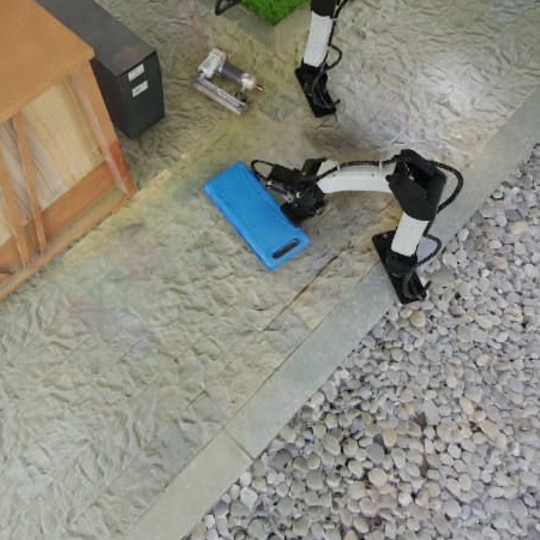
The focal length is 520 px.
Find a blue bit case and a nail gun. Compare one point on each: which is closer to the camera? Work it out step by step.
Blue bit case: pixel (259, 222), depth ~ 141.9 cm
Nail gun: pixel (217, 63), depth ~ 169.4 cm
Compare the depths: 141.9 < 169.4
Closer to the camera: blue bit case
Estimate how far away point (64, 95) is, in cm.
108.8
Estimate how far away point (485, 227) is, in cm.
153.5
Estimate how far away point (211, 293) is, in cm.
138.9
